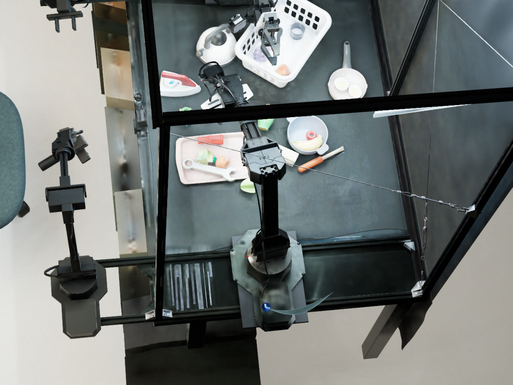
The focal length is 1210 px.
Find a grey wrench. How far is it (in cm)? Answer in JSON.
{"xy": [224, 172], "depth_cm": 352.5}
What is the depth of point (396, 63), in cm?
359.9
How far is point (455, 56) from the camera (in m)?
2.98
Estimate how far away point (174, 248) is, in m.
3.44
